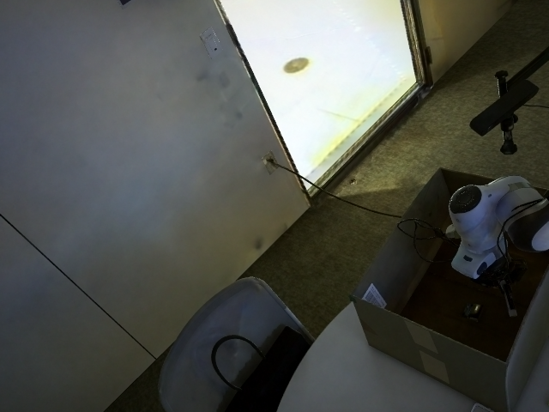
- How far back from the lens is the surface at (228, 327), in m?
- 1.40 m
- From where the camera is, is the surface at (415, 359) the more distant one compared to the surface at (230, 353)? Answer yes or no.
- no
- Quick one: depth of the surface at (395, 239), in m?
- 1.27 m
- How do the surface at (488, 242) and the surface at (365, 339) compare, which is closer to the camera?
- the surface at (488, 242)
